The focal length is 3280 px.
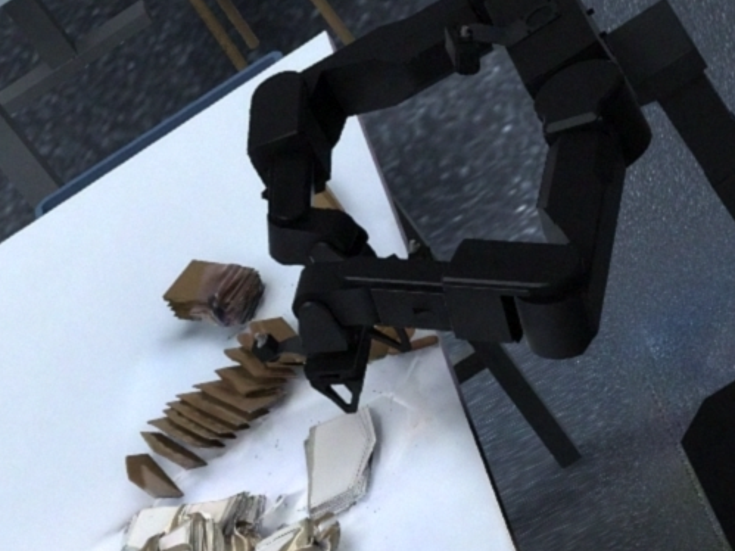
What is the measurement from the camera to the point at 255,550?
414.8 cm

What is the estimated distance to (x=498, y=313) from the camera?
388.4cm

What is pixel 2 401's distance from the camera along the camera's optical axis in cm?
488.2

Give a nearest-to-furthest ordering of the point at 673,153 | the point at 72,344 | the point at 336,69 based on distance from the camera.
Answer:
the point at 336,69, the point at 72,344, the point at 673,153

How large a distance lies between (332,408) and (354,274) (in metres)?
0.450

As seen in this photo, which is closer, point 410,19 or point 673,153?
point 410,19

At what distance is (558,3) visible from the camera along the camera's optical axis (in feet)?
14.149

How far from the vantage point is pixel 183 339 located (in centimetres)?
472.6

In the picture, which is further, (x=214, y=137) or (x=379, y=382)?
(x=214, y=137)

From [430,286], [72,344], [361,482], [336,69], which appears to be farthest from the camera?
[72,344]

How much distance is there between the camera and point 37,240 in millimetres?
5188

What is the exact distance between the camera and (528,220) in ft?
20.108

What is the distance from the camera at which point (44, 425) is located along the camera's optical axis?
187.59 inches

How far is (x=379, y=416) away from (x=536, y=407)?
1.160 meters

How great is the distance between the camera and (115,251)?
5.025 meters

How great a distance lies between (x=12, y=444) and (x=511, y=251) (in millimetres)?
1149

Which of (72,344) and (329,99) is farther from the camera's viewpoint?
(72,344)

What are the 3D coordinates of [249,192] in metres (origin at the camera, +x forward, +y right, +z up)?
(4.931, -0.177, 0.125)

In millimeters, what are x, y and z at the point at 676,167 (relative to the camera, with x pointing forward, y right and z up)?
(5987, 564, 197)

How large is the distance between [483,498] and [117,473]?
704mm

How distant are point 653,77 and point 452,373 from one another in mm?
468

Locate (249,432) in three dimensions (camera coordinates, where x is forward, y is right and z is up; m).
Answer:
(4.455, -0.160, -0.213)

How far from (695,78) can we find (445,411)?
553mm
